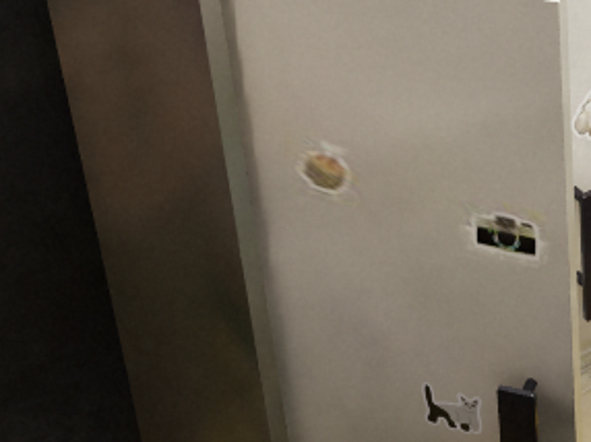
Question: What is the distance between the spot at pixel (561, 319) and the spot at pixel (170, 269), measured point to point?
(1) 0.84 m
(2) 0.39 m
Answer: 2

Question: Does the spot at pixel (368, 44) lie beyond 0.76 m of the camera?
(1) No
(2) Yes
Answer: 2

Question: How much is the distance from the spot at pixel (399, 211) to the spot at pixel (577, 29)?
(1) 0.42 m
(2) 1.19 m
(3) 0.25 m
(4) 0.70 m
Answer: 3

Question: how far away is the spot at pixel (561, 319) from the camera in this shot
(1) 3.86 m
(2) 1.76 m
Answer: 2

